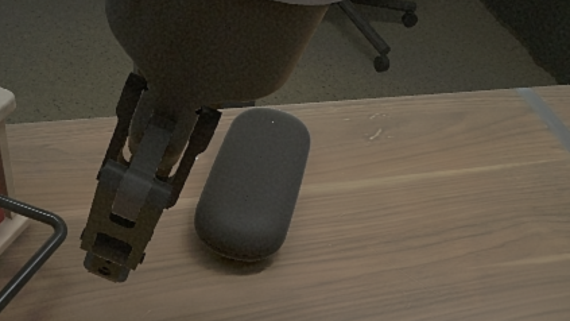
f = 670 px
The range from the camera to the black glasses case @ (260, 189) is 491 mm.
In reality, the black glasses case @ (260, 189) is 68 mm wide.
